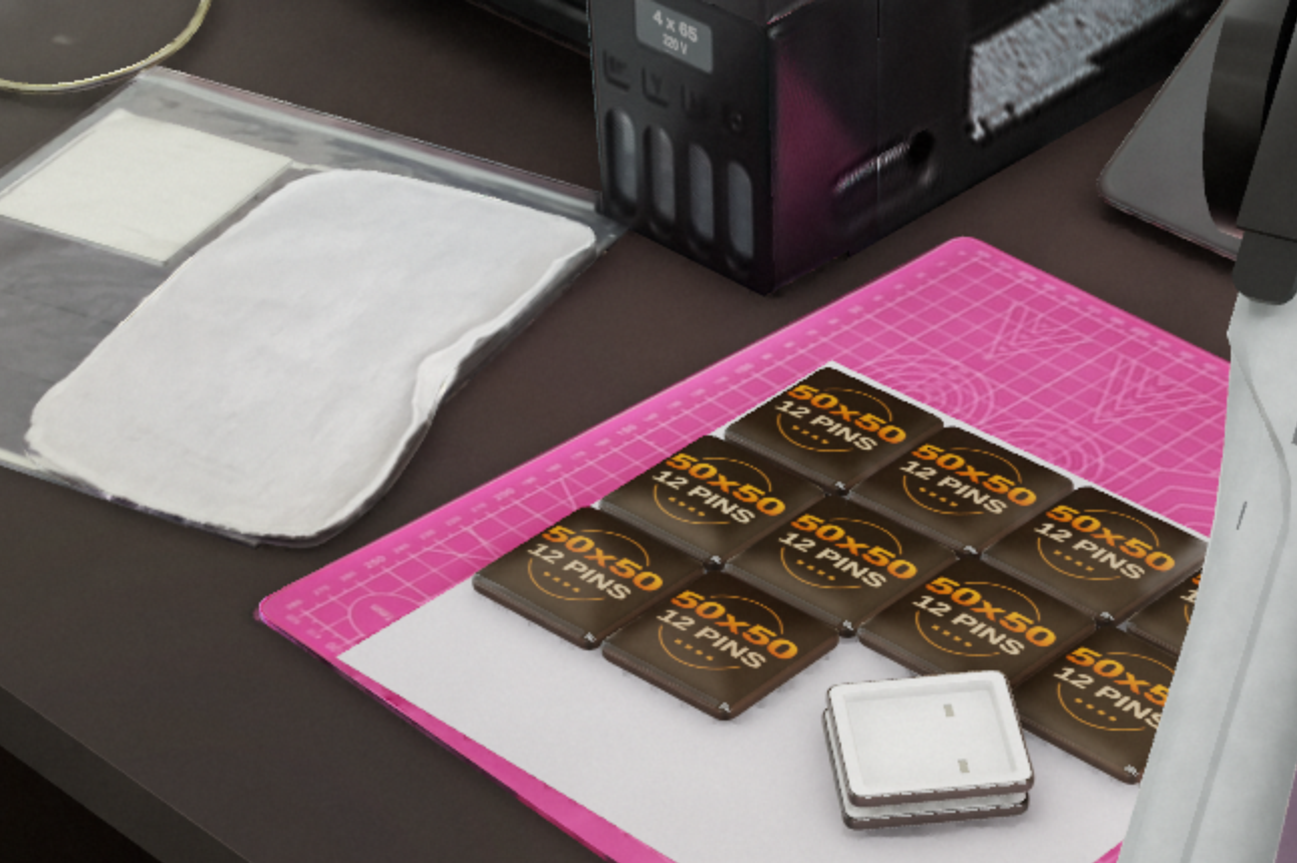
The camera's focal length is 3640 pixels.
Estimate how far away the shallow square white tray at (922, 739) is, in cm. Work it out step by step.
Actual size: about 5.0 cm
Edges: (835, 747), (1021, 730)
Size in the image = sqrt((1021 - 835)^2 + (747 - 730)^2) = 187 px
Distance = focal length * actual size / size in the image = 3640 * 5.0 / 187 = 97.3 cm
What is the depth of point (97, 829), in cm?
172.5
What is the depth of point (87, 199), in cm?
125.7
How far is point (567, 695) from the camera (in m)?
1.021
